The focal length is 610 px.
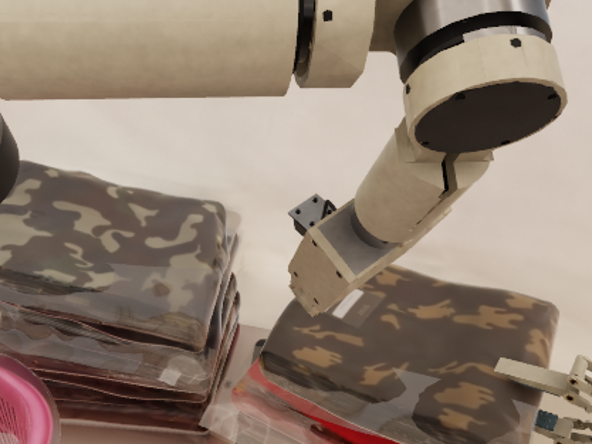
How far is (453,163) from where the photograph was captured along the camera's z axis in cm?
27.8

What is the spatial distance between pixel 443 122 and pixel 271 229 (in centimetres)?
56.2

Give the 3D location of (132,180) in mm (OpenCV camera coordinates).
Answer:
(-211, -53, 774)

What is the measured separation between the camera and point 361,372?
57.8cm

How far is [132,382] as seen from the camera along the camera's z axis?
2.159 ft

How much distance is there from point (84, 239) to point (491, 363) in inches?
17.48

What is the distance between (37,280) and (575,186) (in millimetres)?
526

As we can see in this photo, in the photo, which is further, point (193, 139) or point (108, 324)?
point (193, 139)

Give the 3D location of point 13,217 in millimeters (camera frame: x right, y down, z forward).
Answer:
(-316, -5, 657)

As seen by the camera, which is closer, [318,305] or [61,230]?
[318,305]

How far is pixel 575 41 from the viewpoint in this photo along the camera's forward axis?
443 millimetres

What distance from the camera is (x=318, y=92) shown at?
54.8cm

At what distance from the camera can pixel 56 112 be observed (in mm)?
693

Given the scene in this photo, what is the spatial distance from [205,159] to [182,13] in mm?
506

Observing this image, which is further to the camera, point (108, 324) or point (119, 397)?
point (119, 397)

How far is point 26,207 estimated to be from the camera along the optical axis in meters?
0.67

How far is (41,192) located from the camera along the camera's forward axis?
0.69m

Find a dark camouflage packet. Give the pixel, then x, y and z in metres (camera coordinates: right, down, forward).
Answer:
(410, 387), at (0.104, 0.152, 0.561)
